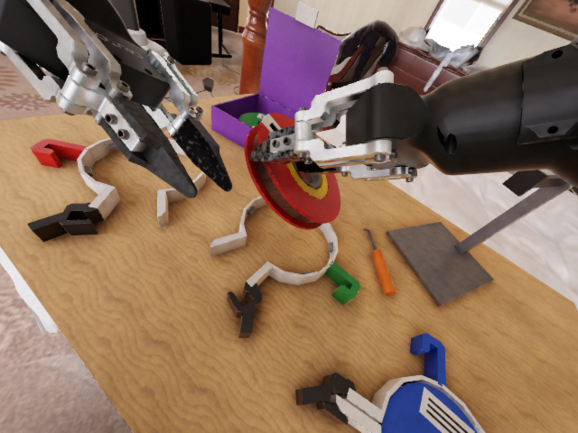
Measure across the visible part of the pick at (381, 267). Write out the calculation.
True size: about 12.5 cm
Endpoints: (368, 229), (391, 295)
Size in pixels = sqrt((391 - 368)^2 + (295 - 229)^2) = 70 px
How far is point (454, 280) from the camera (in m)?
0.384
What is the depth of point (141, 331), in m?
0.212
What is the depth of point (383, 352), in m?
0.271
